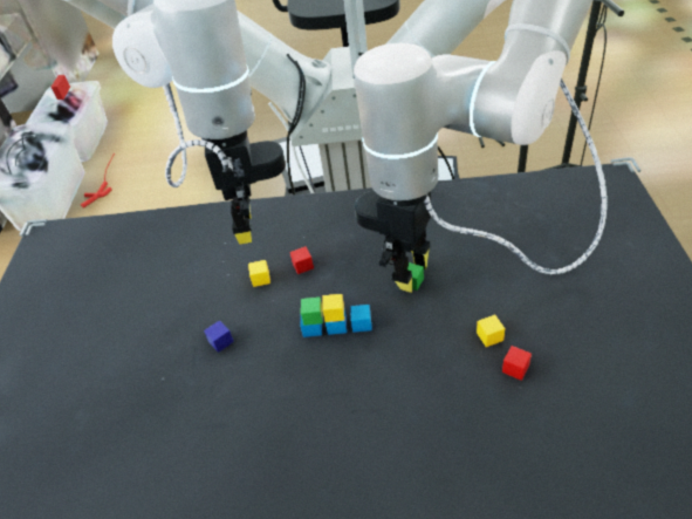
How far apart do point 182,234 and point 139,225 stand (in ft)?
0.328

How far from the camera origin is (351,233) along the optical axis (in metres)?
1.111

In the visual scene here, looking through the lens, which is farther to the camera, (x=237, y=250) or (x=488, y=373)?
(x=237, y=250)

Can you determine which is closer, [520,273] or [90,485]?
[90,485]

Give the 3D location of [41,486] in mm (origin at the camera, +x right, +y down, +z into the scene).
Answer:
(-413, 308, 823)

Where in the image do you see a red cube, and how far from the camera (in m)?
(518, 356), 0.849 m

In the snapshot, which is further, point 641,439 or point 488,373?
point 488,373

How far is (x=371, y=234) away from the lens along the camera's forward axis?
1103mm

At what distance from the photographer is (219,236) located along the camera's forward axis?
1.147 metres

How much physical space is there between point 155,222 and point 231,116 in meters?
0.455

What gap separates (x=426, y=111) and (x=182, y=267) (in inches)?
22.15

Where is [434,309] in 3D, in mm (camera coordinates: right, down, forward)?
(143, 81, 963)

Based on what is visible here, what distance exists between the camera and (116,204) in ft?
8.259

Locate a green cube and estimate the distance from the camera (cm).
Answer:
(309,314), 91.2 cm

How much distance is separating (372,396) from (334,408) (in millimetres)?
58

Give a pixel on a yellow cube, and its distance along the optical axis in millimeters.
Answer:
[335,302], 917 millimeters

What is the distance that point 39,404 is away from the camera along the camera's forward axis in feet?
3.015

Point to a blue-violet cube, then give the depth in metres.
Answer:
(218, 339), 0.934 metres

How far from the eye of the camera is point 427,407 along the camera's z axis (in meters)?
0.842

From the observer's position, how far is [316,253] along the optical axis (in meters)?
1.084

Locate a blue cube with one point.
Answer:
(362, 322)

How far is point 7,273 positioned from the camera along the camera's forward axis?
113.7cm
